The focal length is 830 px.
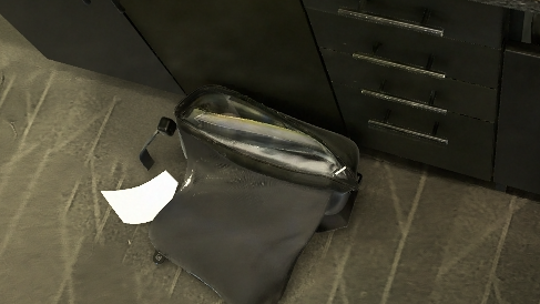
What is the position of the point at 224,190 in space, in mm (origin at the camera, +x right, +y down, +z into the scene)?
(-98, 83, 1794)

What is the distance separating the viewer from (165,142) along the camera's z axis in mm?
2031

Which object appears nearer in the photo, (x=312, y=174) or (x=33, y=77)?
(x=312, y=174)

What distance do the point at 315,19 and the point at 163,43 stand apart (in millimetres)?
459

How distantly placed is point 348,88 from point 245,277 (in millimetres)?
538

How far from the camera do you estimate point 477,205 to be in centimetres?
180.4

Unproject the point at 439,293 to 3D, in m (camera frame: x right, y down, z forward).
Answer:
(0.358, 0.298, 1.756)

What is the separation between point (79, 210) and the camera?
201.9cm

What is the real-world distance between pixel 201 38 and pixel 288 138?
0.287m

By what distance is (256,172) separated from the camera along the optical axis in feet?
5.634

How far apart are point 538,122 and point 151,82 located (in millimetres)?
924

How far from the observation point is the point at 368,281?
179.9 cm

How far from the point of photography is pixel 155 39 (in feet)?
5.461

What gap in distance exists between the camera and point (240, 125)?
1.750m

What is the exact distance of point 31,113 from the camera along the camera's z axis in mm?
2145

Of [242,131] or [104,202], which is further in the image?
[104,202]

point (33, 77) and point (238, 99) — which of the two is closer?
point (238, 99)

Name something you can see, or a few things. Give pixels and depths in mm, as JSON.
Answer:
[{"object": "shoulder bag", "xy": [311, 178], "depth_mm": 1675}, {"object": "drawer", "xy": [387, 46], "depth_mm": 1310}]
